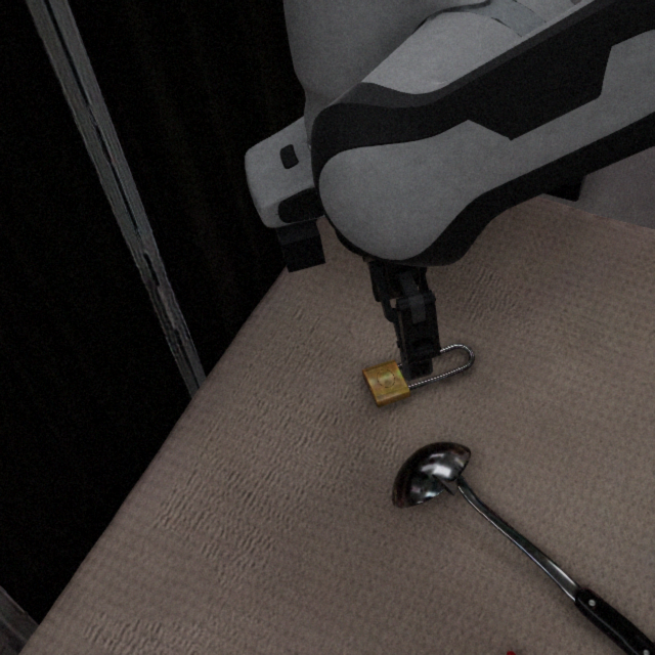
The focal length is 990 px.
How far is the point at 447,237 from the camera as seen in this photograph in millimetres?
472

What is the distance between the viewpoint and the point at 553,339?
902mm

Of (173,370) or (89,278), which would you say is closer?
(89,278)

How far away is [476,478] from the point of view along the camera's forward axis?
2.711 feet

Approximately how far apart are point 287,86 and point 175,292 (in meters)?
0.375

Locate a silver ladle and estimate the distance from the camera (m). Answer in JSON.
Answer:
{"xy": [439, 462], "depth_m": 0.787}

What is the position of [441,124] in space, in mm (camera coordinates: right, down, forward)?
(50, -88, 430)

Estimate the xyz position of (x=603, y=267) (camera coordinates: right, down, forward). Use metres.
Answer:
(0.264, -0.057, 0.945)

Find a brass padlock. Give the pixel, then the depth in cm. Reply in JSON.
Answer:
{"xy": [387, 375], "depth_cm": 88.1}

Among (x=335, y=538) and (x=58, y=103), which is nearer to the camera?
(x=335, y=538)

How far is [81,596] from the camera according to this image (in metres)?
0.801

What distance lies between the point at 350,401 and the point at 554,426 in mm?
179

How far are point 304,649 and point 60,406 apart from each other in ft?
1.278

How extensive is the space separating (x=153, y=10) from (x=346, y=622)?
592 millimetres

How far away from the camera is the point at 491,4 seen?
19.86 inches

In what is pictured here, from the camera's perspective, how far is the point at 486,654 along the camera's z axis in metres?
0.739

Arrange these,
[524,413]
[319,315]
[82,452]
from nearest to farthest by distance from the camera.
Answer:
1. [524,413]
2. [319,315]
3. [82,452]

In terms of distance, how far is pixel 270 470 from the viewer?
85.3 centimetres

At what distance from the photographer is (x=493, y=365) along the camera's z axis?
0.892 m
